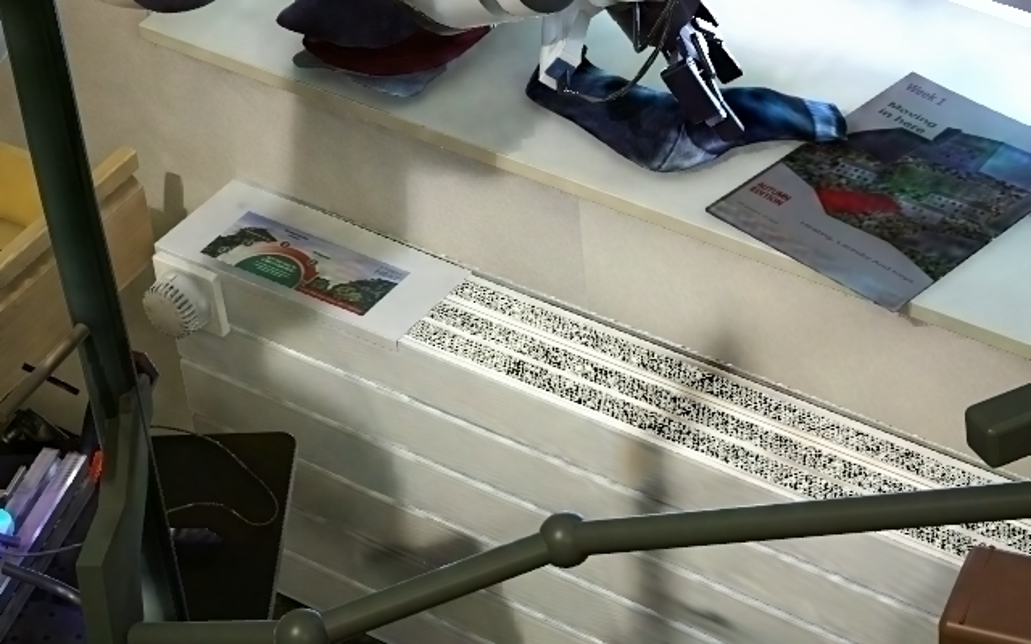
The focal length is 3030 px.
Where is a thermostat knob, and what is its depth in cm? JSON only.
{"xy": [179, 316], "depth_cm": 296.0}
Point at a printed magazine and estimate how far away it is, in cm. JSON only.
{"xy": [902, 205], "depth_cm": 266.2}
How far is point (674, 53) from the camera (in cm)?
266.2
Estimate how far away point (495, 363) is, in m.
2.82
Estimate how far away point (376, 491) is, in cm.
302.0
